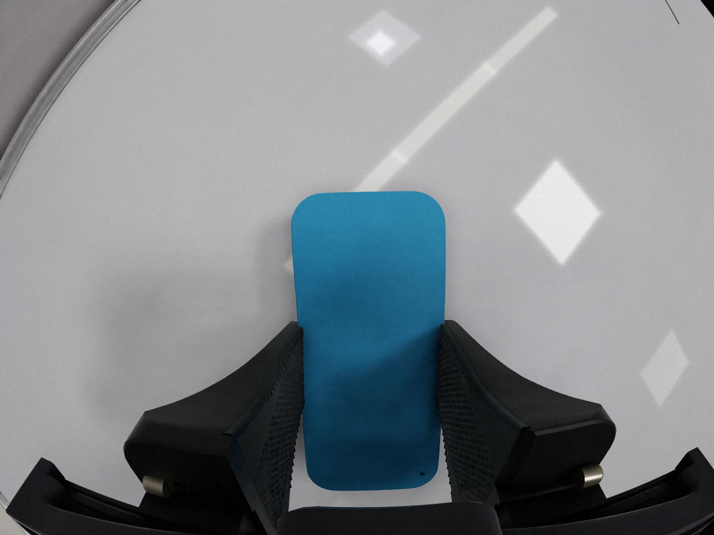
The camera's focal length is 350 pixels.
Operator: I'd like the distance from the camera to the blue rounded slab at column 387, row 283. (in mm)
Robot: 108 millimetres.
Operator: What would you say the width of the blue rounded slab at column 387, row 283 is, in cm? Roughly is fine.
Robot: 4 centimetres.
